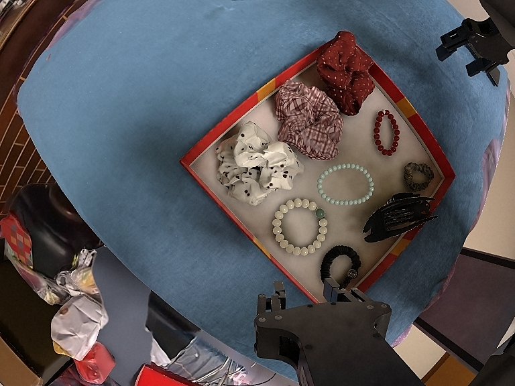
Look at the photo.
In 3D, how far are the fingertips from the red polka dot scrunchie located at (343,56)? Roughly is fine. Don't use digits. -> Twenty-four centimetres.
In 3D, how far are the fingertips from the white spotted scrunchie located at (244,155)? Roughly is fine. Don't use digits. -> Thirteen centimetres.
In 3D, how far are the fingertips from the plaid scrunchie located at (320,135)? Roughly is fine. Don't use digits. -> Sixteen centimetres.
